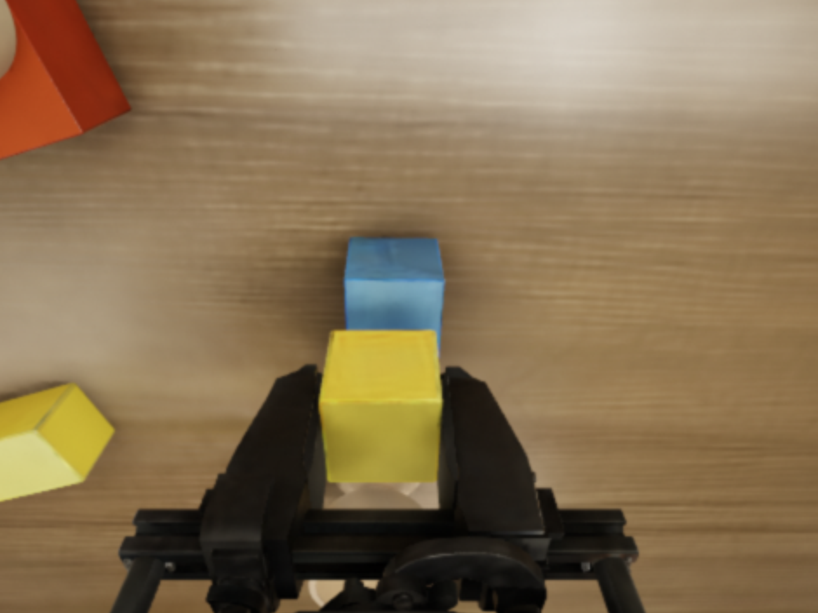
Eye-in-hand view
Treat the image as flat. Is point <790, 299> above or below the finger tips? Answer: Above.
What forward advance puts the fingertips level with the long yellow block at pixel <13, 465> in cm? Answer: 2.6 cm.
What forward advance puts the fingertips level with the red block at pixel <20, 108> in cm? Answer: 2.6 cm.
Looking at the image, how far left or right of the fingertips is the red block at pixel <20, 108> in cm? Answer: Left 8.8 cm.
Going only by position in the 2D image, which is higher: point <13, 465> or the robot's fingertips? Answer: The robot's fingertips.
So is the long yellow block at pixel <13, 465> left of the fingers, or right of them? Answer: Left.
